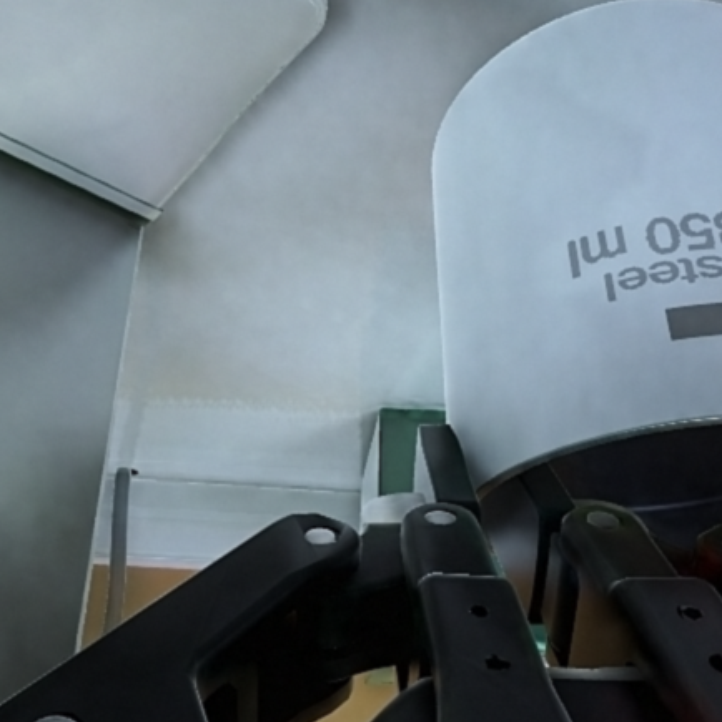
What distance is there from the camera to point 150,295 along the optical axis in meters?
0.345

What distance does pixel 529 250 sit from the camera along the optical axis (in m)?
0.152

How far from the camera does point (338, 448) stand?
478 millimetres

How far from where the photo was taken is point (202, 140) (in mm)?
238

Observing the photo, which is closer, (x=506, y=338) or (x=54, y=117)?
(x=506, y=338)

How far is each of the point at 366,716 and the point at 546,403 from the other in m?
0.412

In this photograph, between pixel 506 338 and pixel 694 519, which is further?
pixel 694 519

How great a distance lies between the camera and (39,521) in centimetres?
21.0

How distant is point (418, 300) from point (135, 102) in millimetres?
154

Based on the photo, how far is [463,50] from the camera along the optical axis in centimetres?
24.0

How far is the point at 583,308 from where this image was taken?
0.140 metres

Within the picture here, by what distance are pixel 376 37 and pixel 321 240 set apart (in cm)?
9.1

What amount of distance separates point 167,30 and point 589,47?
0.102 metres

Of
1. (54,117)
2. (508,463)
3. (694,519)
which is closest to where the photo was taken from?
(508,463)

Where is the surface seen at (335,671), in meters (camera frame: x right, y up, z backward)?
(-0.004, -0.045, -0.120)

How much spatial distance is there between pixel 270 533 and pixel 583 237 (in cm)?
7.3

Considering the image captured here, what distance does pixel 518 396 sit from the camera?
14.3 cm

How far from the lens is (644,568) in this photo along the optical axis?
0.370ft

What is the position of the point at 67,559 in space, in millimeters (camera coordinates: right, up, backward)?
(-74, -50, -211)

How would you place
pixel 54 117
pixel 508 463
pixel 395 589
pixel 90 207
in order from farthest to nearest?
pixel 90 207, pixel 54 117, pixel 508 463, pixel 395 589

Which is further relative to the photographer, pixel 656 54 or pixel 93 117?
pixel 93 117

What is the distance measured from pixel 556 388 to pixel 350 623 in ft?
0.165

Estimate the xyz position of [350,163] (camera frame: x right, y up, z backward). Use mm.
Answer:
(-4, 64, -279)
